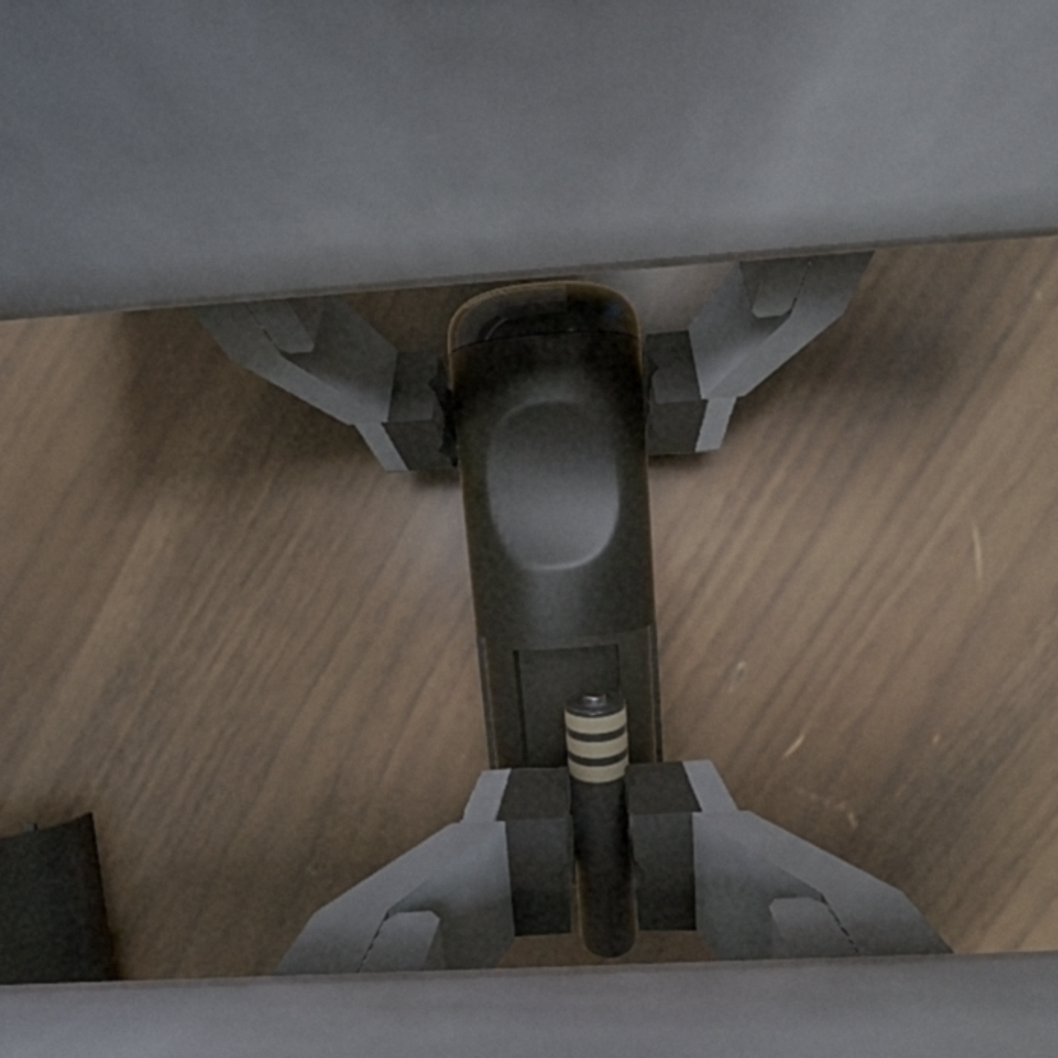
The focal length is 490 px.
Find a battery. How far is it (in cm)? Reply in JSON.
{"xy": [589, 799], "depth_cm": 7.9}
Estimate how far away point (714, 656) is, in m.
0.123
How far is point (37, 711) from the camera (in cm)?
12.8
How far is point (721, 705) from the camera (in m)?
0.125
